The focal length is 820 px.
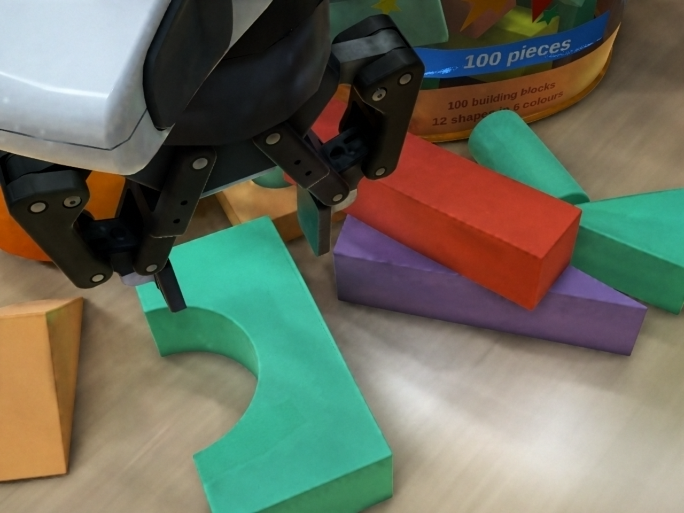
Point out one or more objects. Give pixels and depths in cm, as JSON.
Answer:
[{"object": "red block", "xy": [519, 218], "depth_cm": 36.4}, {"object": "purple triangle", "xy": [381, 270], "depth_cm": 40.4}]

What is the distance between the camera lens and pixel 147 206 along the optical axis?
279 mm

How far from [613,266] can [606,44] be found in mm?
174

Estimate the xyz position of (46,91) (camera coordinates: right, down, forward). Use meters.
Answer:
(-0.049, -0.028, 0.138)

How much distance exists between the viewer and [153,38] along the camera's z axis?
0.467ft

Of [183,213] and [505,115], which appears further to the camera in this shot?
[505,115]

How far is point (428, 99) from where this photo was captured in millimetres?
491

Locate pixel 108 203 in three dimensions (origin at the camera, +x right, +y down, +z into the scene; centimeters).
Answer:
(-11.5, -2.6, 40.3)

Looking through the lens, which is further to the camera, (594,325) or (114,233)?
(594,325)

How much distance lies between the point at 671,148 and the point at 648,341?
0.491 feet

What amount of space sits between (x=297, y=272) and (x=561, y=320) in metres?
0.129

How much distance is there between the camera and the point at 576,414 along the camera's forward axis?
0.381m

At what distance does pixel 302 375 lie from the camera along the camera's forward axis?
358 millimetres

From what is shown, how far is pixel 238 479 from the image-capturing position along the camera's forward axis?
12.84 inches

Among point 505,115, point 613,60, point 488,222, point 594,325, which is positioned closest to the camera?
point 488,222

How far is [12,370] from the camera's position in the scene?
36.8 centimetres

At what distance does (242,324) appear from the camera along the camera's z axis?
0.377 meters

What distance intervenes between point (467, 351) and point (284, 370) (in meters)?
0.100
